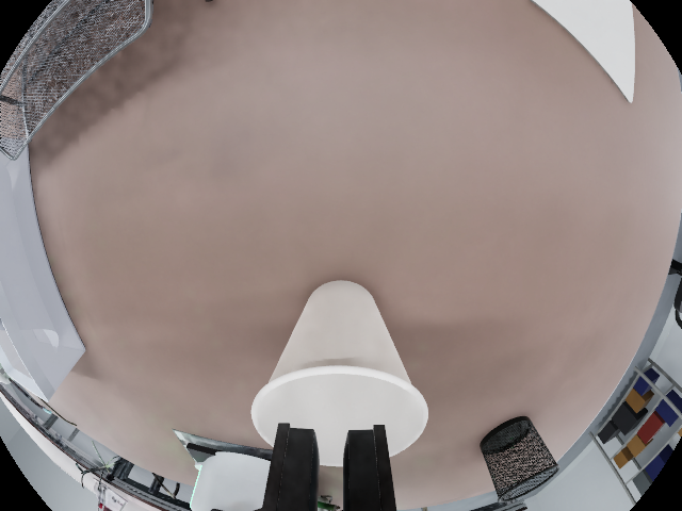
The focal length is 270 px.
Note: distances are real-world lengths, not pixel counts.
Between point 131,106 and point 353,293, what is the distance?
0.761 ft

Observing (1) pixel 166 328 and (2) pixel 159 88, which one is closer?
(2) pixel 159 88

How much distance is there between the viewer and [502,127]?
0.153m

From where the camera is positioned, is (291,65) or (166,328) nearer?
(291,65)

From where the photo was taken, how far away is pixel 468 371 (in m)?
0.222

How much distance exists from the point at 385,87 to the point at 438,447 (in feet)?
1.293

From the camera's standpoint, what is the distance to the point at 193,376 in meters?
0.229

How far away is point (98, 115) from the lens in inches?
5.67

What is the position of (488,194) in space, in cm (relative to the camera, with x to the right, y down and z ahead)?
(10.7, -4.4, 16.9)

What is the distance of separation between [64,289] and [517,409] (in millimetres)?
598

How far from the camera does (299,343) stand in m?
0.116

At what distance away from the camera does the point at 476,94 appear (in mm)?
146

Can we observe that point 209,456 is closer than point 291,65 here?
No

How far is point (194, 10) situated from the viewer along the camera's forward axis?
121mm

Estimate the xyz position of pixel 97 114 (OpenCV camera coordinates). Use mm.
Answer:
(-221, -128, 144)

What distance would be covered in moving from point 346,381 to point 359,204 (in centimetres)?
12.0

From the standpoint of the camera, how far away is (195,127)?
15.5 cm
